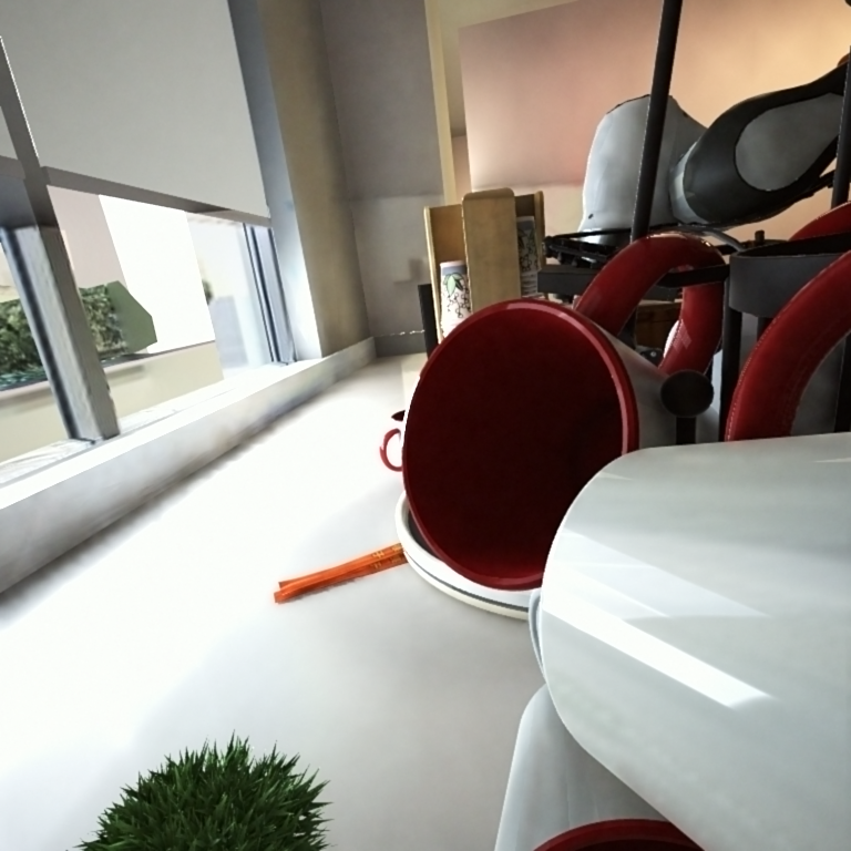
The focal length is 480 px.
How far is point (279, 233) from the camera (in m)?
1.697
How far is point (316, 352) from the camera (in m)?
1.806
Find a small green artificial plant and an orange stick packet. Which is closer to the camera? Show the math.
Small green artificial plant: at (227, 802), depth ≈ 21.2 cm
Orange stick packet: at (378, 557), depth ≈ 59.2 cm
Comparison: 21.2 < 59.2
Answer: small green artificial plant
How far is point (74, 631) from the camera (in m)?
0.538
